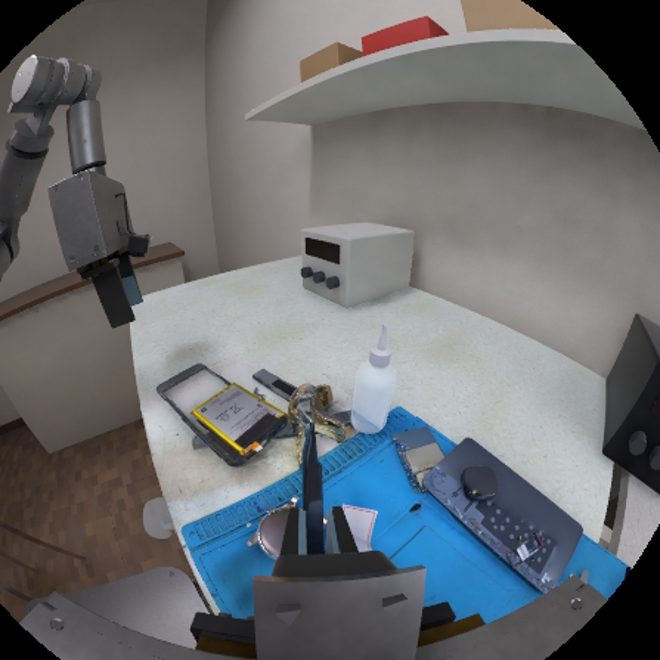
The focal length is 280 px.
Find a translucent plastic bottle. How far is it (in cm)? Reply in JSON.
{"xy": [369, 378], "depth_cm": 21.6}
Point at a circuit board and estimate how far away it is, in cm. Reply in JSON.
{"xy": [418, 443], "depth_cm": 23.0}
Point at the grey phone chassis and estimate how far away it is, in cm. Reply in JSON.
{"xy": [516, 501], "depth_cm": 15.4}
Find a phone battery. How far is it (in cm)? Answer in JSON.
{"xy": [229, 414], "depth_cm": 26.1}
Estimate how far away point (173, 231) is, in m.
1.501
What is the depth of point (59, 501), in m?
0.849
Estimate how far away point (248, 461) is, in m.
0.230
